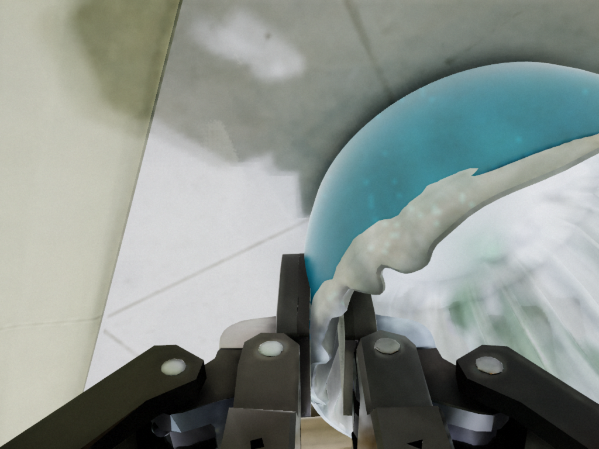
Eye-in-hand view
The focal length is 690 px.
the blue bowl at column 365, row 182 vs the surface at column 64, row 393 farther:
the surface at column 64, row 393
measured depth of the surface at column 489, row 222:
20.2 cm
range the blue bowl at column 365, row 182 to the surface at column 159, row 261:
7.6 cm
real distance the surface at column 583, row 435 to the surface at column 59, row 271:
13.6 cm
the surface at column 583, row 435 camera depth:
11.2 cm
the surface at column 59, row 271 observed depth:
18.7 cm
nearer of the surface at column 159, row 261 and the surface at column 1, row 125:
the surface at column 1, row 125
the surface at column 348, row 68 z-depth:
16.5 cm
